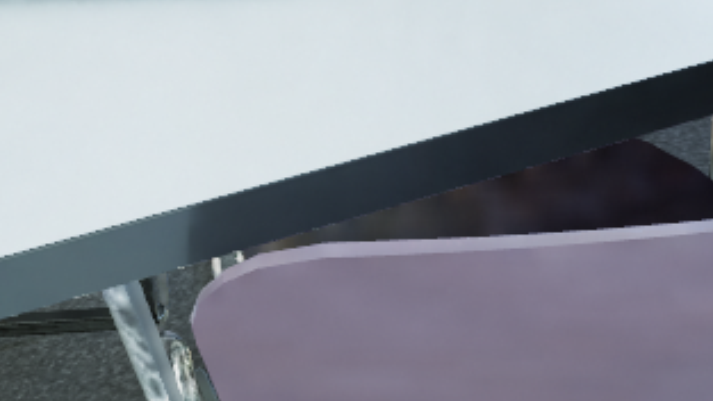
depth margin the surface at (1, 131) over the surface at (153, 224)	7 cm
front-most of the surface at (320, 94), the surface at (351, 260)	the surface at (351, 260)
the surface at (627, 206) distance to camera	75 cm
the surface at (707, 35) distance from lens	35 cm
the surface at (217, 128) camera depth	34 cm
